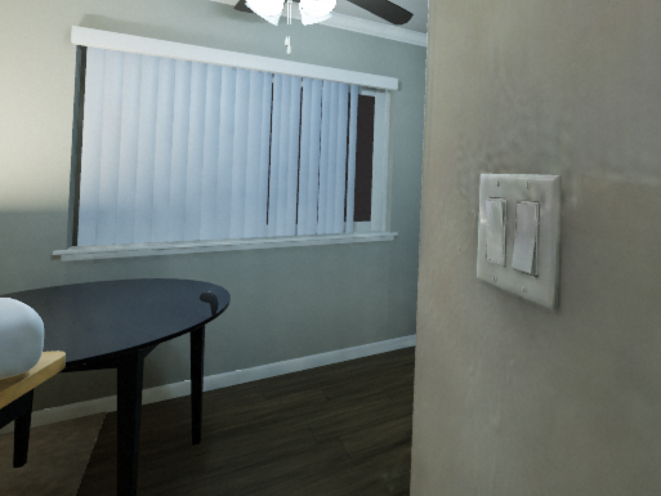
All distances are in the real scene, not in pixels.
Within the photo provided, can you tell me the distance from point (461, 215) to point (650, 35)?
28.3cm

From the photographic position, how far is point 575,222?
29.8cm

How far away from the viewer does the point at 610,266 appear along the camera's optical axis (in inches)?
10.64

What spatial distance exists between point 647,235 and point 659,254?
1.5cm

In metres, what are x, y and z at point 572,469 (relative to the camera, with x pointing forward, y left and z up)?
(0.332, -0.203, -0.179)

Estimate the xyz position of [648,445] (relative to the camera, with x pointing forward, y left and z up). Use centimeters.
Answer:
(25.9, -22.0, -13.6)

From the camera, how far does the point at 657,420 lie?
0.818ft

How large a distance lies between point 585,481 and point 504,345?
0.411ft

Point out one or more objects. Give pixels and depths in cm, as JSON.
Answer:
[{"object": "light switch rocker", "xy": [528, 220], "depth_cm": 34.4}, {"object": "white light switch", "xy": [537, 287], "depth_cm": 34.3}]

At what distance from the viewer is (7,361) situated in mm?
694

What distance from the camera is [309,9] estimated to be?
149.6 cm

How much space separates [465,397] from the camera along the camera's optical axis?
1.591 ft

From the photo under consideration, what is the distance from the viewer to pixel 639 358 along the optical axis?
0.256 m

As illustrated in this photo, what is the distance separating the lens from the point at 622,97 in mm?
238
